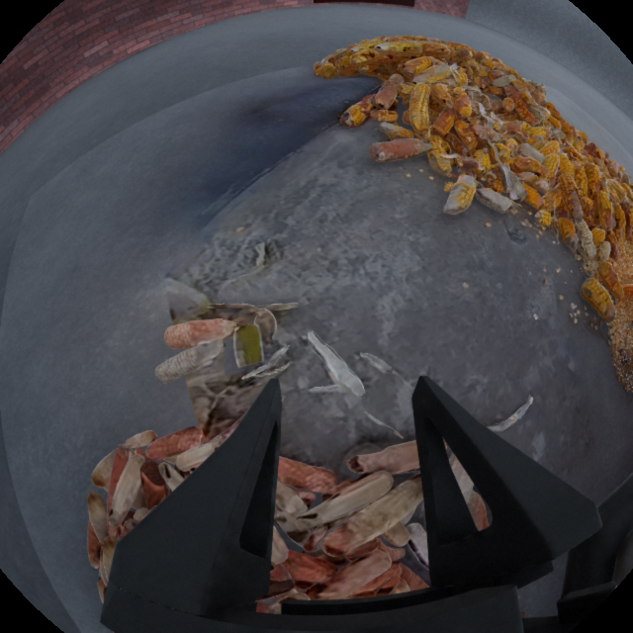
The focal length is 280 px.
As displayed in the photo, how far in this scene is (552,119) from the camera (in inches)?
16.06

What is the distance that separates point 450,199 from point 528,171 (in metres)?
0.211

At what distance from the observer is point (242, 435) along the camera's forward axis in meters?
0.064

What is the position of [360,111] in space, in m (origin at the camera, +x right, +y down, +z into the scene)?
(0.079, -0.367, 0.401)

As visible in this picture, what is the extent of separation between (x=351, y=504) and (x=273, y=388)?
16.9 centimetres

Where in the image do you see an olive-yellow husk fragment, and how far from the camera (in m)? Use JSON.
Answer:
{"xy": [251, 350], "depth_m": 0.260}

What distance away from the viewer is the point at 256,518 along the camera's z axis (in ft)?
0.237

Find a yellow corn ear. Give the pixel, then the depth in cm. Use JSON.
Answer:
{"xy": [607, 221], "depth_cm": 29.0}

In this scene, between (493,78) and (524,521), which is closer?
(524,521)

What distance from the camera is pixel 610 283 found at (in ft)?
0.943

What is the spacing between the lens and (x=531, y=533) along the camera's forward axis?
0.030 m

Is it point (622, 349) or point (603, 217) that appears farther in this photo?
point (603, 217)

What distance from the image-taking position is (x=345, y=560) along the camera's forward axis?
0.187 meters

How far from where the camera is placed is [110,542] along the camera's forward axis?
15.6 cm

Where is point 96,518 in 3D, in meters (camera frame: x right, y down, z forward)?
(-0.226, 0.207, 0.167)

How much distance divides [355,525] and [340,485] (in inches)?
1.59

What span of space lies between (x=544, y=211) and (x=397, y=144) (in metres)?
0.281

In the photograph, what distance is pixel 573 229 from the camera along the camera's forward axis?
313mm

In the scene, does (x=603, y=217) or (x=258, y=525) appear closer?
(x=258, y=525)
